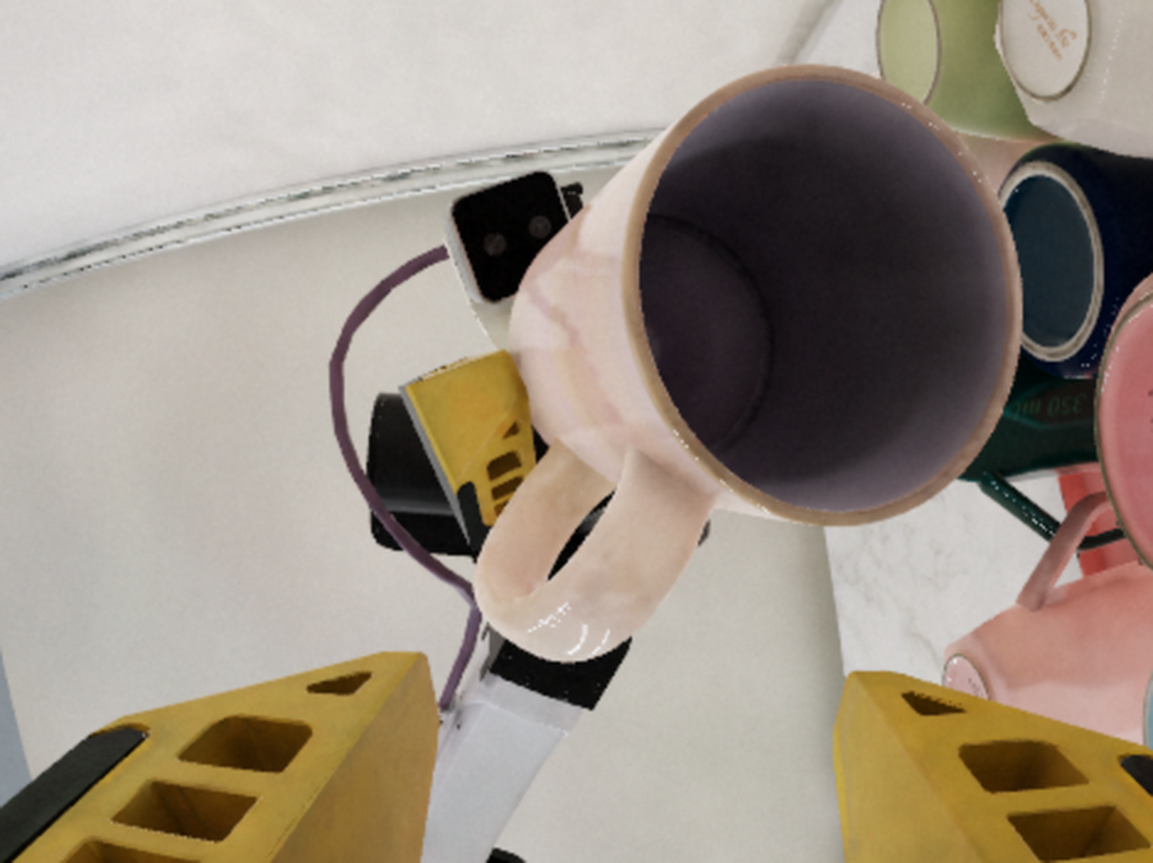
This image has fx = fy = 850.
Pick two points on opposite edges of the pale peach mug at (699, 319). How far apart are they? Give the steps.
True size ≈ 6.8 cm
Endpoints: (628, 164), (794, 523)
Size in the image = √((794 − 628)² + (523 − 164)²) = 396 px
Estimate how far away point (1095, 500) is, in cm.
31.5
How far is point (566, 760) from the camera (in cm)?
87.6
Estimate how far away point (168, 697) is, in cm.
81.7
